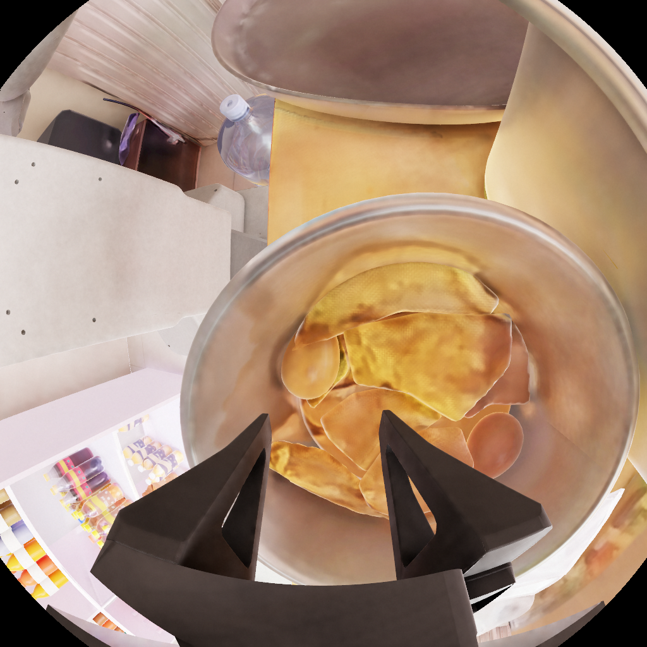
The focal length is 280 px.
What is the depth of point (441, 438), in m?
0.13
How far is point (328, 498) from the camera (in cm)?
14.9
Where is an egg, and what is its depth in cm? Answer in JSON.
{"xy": [318, 369], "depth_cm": 15.7}
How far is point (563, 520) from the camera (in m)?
0.07
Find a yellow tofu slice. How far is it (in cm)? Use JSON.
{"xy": [446, 355], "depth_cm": 13.3}
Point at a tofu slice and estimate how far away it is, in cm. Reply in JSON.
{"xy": [445, 289], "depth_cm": 13.0}
